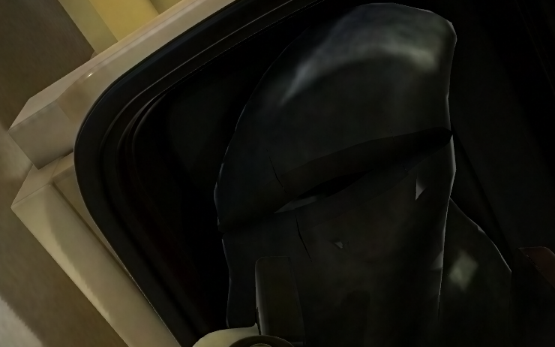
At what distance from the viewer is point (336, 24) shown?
0.235 m

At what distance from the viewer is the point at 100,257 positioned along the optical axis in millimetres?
282

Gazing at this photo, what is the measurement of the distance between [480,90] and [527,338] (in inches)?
4.84

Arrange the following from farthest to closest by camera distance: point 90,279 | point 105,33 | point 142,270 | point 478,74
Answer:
point 105,33
point 90,279
point 478,74
point 142,270

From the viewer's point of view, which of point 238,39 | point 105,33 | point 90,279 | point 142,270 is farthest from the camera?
point 105,33

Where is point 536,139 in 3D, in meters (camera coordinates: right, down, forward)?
(0.088, -0.012, 0.273)

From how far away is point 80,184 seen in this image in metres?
0.227

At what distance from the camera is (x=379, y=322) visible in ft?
0.780

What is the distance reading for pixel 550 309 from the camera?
146 mm

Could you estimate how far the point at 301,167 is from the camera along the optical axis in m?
0.220

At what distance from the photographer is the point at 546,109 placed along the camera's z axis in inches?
10.02

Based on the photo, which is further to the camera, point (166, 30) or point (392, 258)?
point (166, 30)

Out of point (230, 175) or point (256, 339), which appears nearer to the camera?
point (256, 339)

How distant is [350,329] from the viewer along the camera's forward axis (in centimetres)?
23.4

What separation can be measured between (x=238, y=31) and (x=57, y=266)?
0.312 m

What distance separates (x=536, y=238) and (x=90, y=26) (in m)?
0.201

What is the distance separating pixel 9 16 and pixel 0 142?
0.510 ft

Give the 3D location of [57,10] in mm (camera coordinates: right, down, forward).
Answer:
(-202, -149, 723)

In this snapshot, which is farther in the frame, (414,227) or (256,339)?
(414,227)

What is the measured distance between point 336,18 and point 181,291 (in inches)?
3.82

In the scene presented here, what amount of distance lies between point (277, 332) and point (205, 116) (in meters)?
0.142

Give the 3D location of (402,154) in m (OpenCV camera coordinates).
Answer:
(0.037, -0.006, 0.233)

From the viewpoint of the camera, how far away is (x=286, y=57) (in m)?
0.235
